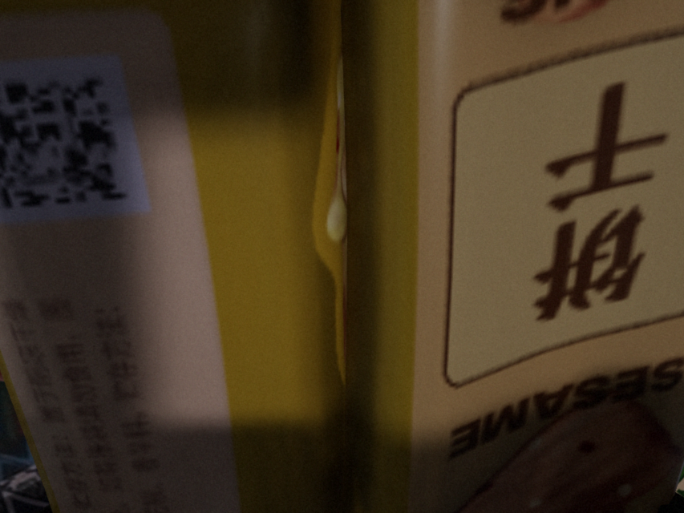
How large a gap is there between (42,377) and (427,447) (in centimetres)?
4.0

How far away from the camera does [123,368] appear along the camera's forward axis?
0.08 metres

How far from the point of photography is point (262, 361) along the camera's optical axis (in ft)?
0.25

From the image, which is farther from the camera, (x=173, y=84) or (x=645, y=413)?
(x=645, y=413)

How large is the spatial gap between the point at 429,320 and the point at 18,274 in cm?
3.8

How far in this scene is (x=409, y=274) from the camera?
0.07 m

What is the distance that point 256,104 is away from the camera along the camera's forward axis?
0.06 metres

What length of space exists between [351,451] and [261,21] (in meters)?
0.05

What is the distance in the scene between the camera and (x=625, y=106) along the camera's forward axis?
0.237 ft

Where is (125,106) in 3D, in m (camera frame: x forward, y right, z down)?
(0.062, -0.018, -0.012)

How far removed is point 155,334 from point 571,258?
0.04 m

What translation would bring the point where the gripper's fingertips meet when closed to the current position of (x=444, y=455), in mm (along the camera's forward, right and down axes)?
(-33, 8, -16)

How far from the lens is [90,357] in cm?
7.5

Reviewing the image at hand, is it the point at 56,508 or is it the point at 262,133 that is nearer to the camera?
the point at 262,133

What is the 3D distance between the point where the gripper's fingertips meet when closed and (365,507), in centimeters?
2.8

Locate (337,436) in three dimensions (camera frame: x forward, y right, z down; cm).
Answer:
(8.5, 0.0, 2.0)

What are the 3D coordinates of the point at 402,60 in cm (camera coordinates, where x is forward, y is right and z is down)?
(6.4, 0.5, -1.6)

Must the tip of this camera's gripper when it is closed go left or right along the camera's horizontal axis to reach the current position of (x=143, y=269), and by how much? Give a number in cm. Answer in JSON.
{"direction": "left", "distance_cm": 2.1}

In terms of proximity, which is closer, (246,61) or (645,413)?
(246,61)

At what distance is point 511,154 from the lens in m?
0.07

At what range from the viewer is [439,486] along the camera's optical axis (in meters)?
0.08

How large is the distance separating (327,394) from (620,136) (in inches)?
1.53

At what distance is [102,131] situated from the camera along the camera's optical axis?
0.208ft

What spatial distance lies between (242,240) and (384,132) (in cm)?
1.6
